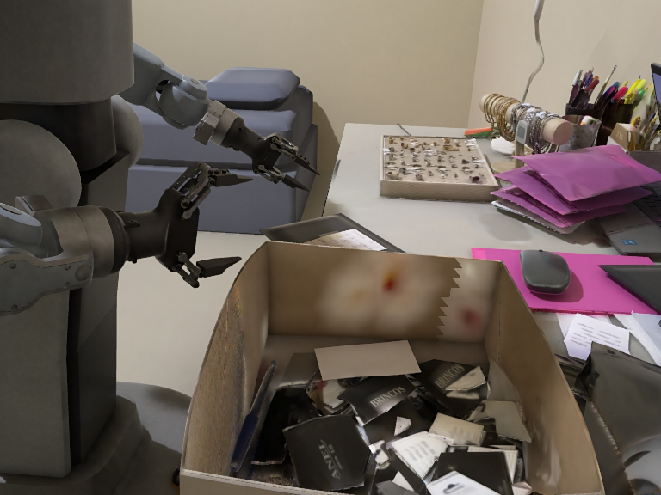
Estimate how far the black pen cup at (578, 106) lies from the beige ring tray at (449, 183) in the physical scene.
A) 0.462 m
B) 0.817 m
A)
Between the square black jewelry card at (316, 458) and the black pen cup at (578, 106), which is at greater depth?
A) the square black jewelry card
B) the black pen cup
B)
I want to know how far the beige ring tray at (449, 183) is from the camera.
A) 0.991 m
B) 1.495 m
A)
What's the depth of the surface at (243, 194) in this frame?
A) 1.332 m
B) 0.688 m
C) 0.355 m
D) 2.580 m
D)
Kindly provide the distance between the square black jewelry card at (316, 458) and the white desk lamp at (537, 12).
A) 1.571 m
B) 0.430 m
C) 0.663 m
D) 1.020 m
D)
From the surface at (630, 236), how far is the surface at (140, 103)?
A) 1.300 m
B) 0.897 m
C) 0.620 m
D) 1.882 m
B)
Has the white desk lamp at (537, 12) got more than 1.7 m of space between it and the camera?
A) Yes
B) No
B)
